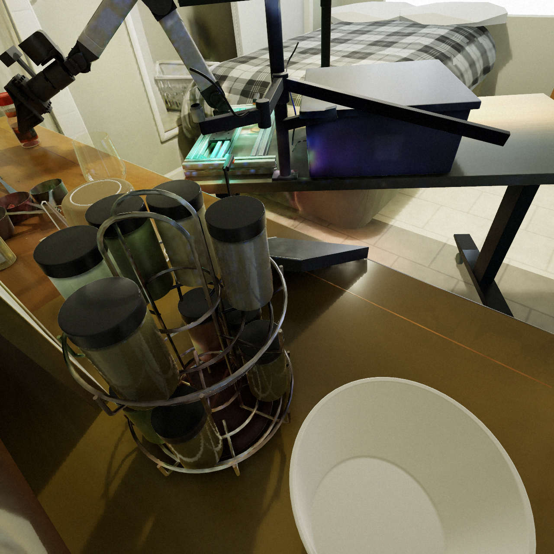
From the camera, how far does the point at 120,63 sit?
200.1 centimetres

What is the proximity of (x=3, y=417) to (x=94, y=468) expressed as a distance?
0.141m

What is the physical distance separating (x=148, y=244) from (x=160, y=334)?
0.086 metres

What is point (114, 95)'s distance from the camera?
204.1 centimetres

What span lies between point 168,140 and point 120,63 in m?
0.540

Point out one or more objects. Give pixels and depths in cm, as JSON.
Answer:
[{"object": "dark flat slab", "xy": [299, 258], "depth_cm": 45.6}, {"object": "clear glass", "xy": [98, 146], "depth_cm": 68.5}, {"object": "wire spice rack", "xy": [227, 396], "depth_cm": 38.3}]

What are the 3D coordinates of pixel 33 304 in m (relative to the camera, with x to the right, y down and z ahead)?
(-0.372, 0.041, 0.523)

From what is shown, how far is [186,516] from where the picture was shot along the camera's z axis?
31.1 cm

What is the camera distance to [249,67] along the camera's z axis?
2.142 m

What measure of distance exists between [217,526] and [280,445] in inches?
3.44

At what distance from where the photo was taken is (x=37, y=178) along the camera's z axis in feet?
2.750

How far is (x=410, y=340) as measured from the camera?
429 millimetres

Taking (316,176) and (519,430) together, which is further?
(316,176)

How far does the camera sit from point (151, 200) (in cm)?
26.5

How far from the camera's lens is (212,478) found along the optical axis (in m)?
0.332

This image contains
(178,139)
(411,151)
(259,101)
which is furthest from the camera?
(178,139)

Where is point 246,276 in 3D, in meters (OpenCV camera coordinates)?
(-0.024, -0.001, 0.262)

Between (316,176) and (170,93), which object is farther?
(170,93)
